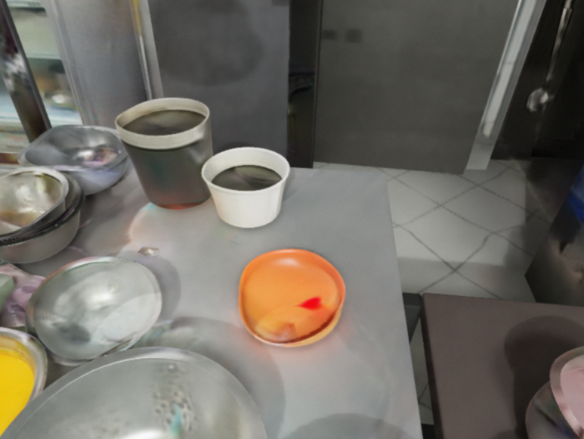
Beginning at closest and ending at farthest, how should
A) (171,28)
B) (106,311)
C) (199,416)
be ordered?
(199,416) < (106,311) < (171,28)

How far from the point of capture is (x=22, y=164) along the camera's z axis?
0.71m

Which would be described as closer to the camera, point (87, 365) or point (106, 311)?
point (87, 365)

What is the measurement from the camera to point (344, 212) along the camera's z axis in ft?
2.50

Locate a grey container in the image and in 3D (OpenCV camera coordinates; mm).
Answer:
(167, 182), at (-203, -61, 698)

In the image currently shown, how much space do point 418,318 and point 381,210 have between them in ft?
0.69

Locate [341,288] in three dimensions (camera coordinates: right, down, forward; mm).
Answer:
(66, 93, 583)

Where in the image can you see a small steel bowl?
(97, 288)

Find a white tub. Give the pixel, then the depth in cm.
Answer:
[253, 177], 74.2 cm

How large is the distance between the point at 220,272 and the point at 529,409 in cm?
44.9

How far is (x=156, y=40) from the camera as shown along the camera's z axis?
59.58 inches

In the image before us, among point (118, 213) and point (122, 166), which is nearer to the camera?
point (118, 213)

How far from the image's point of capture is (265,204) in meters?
0.69

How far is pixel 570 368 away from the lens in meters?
0.56

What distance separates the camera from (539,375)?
2.153 ft

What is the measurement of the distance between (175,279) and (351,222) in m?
0.31

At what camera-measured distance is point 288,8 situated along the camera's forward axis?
143.2 cm

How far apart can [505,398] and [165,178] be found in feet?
1.98

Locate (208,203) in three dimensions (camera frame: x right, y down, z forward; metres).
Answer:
(-0.149, -0.027, 0.767)

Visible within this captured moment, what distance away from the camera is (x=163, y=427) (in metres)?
0.44

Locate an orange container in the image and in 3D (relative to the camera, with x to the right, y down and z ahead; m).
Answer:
[271, 287], at (-0.030, 0.097, 0.617)
